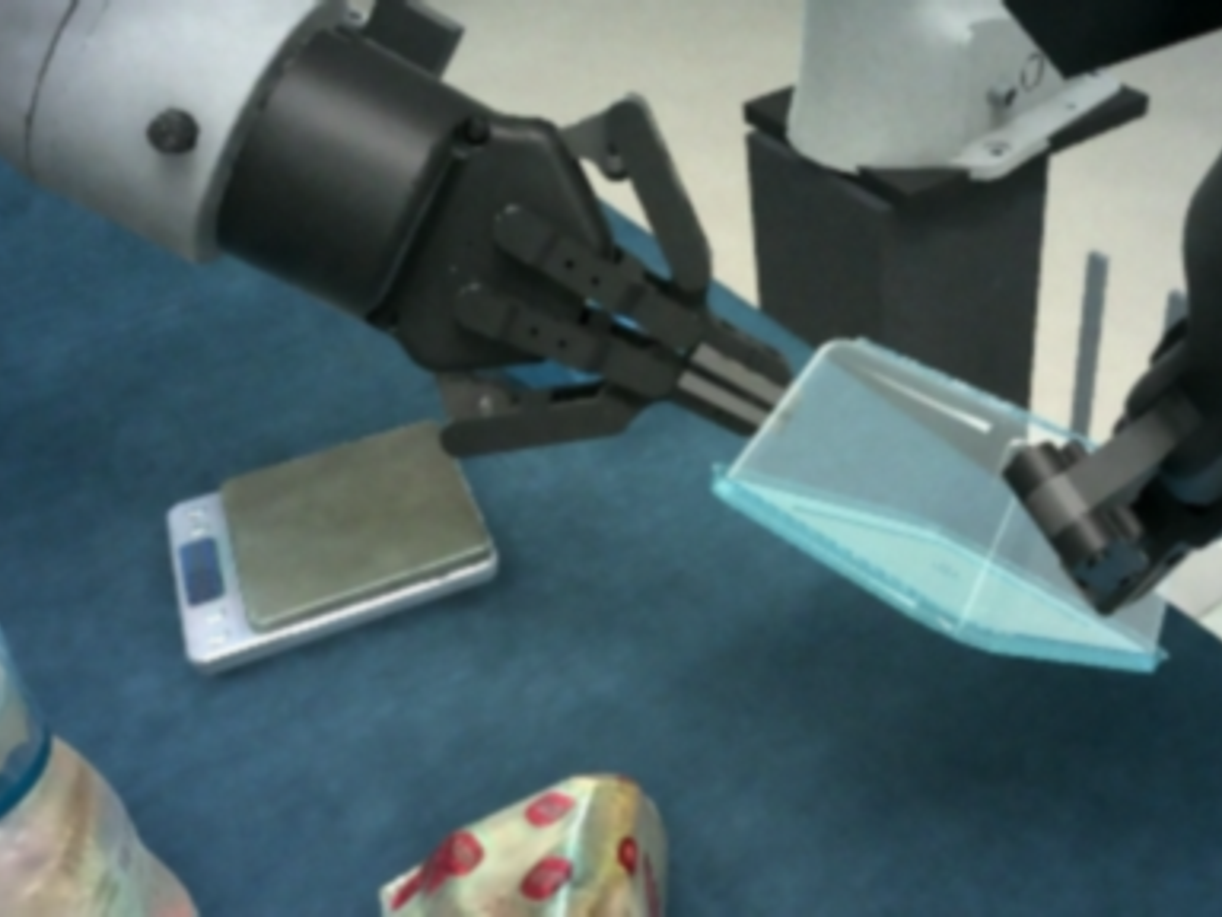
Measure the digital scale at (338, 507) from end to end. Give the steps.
Actual size ≈ 12.2 cm
Edge pixels: (176, 591), (470, 492)
Size in the image = √((470 - 176)² + (591 - 492)²) = 310 px
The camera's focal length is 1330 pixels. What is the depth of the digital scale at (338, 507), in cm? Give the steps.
Distance from the camera = focal length × actual size / size in the image = 1330 × 12.2 / 310 = 52.3 cm
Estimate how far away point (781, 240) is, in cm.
89.2
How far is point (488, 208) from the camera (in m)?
0.390
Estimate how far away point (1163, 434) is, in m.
0.254
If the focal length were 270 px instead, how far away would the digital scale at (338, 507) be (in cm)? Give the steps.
Distance from the camera = focal length × actual size / size in the image = 270 × 12.2 / 310 = 10.6 cm
